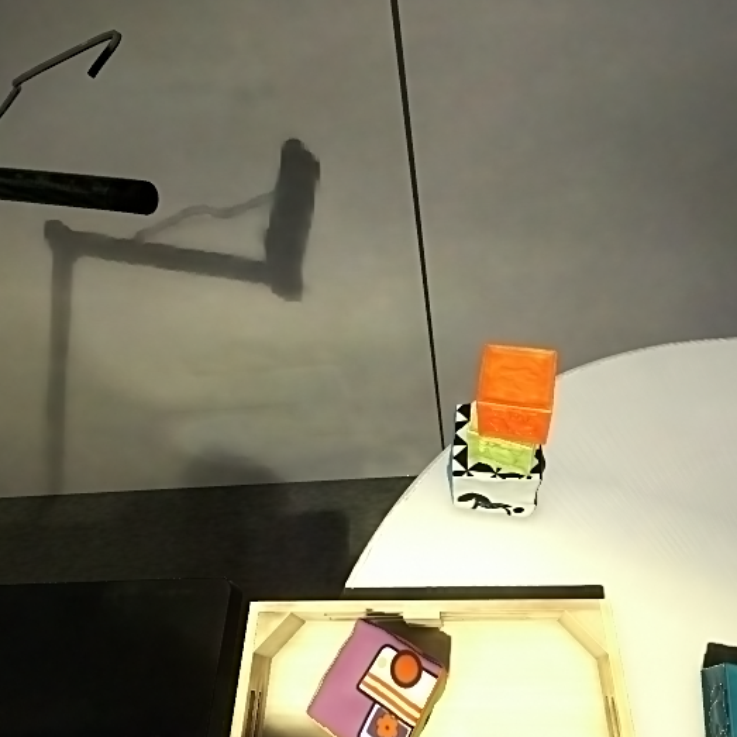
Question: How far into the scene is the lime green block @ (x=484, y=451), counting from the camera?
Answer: 0.463 meters

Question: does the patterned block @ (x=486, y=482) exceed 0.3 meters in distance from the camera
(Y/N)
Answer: Y

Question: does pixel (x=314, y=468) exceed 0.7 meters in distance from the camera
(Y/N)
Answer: Y

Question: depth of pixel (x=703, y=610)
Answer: 0.458 meters

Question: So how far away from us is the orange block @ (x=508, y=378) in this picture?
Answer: 0.403 meters

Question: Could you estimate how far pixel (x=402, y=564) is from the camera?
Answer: 0.525 meters

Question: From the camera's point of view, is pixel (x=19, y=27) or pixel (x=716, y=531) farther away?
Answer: pixel (x=19, y=27)

